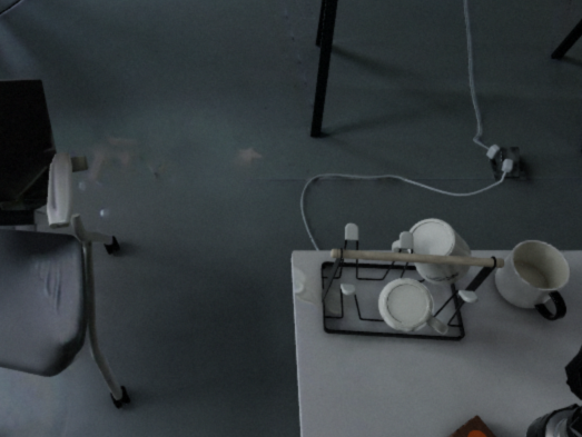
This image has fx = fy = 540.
please estimate depth for the white cup at column 542, row 271
Report lengths in centimetres. Roughly is fine. Use a full sentence.

The white cup at column 542, row 271 appears at a camera distance of 94 cm.

please estimate depth for pixel column 493, row 435
Report lengths in centimetres. Roughly is fine. Use a full sentence.

Pixel column 493, row 435 appears at a camera distance of 78 cm.

please estimate depth for the black wire cup rack at column 466, row 294
Report lengths in centimetres. Roughly is fine. Use a full sentence.

The black wire cup rack at column 466, row 294 appears at a camera distance of 76 cm.

please estimate depth for pixel column 229, row 276
Report lengths in centimetres. Roughly is fine. Use a full sentence.

Pixel column 229, row 276 appears at a camera distance of 174 cm.

please estimate depth for pixel column 404, row 417
Report lengths in centimetres. Roughly is fine. Use a full sentence.

Pixel column 404, row 417 appears at a camera distance of 82 cm.

please estimate depth for pixel column 574, row 303
Report lengths in centimetres. Roughly is fine. Use a full sentence.

Pixel column 574, row 303 appears at a camera distance of 93 cm.

In this image, is pixel column 572, row 374 over 20 cm away from the camera?

yes

Taking depth into account, what's the distance between the black wire cup rack at column 466, row 294 and pixel column 404, row 417, in centimetres? Roughly is fine. Use a full sentence.

The actual distance between the black wire cup rack at column 466, row 294 and pixel column 404, row 417 is close to 21 cm.

